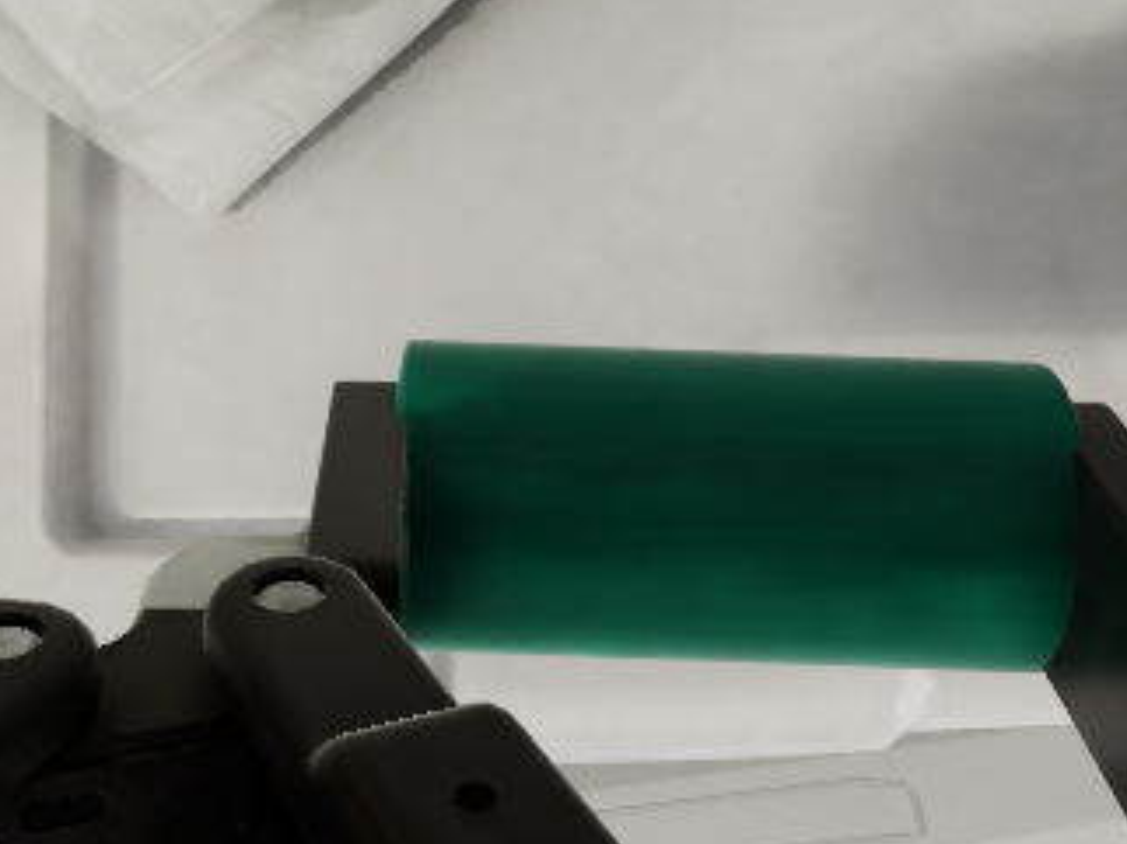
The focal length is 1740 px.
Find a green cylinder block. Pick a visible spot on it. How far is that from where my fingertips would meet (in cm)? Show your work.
Where the fingertips would meet: at (705, 463), depth ≈ 17.0 cm
Green cylinder block: at (792, 460), depth ≈ 15.1 cm
Forward = object depth - fingertip depth = 15.1 - 17.0 = -1.9 cm
Right of the fingertips ≈ 0.5 cm
Down from the fingertips ≈ -0.2 cm
Straight-line distance = √(forward² + right² + down²) = √((-1.9)² + 0.5² + (-0.2)²) = 2.0 cm
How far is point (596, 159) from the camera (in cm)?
23.9
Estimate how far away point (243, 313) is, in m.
0.235
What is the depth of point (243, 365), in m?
0.233
